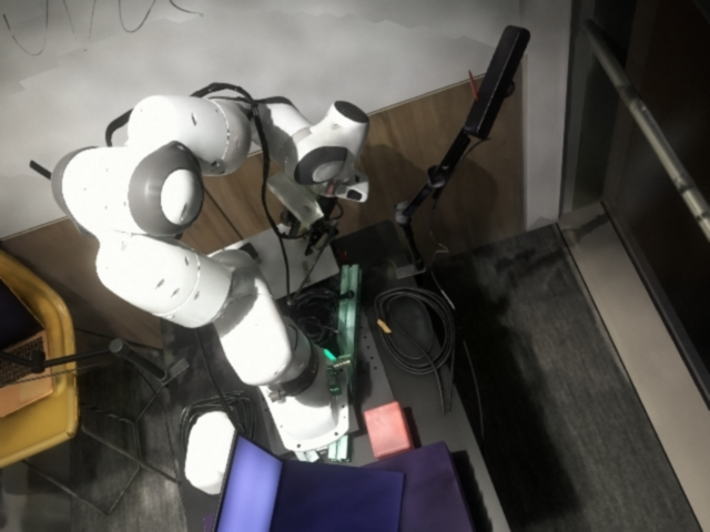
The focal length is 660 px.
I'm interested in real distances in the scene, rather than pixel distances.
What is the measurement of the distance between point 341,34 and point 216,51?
284 millimetres

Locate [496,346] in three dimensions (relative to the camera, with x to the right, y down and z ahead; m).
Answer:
(0.494, 0.281, 2.305)

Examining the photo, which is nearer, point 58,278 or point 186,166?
point 186,166

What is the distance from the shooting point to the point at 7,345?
72.65 inches

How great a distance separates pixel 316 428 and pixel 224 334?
34.0 centimetres

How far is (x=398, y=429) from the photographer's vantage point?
126.8cm

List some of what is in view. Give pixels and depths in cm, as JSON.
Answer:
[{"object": "black cable coil", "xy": [452, 335], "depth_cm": 140.0}, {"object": "dark purple box", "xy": [432, 502], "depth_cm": 115.1}, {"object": "yellow chair", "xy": [39, 425], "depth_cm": 171.7}]

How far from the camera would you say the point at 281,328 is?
1.053 meters

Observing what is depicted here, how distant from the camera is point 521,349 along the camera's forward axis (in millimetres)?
2279

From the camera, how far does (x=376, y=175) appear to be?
78.13 inches

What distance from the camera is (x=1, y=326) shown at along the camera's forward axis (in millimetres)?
1813

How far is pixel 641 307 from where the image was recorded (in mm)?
2250

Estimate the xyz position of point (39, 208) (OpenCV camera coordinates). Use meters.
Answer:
(-0.847, -0.153, 1.771)

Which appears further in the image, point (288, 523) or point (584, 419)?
point (584, 419)

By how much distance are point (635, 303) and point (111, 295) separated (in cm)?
177.5

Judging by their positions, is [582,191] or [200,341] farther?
[582,191]

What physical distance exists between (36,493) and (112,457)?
28.8cm

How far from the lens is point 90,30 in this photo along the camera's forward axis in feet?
4.450
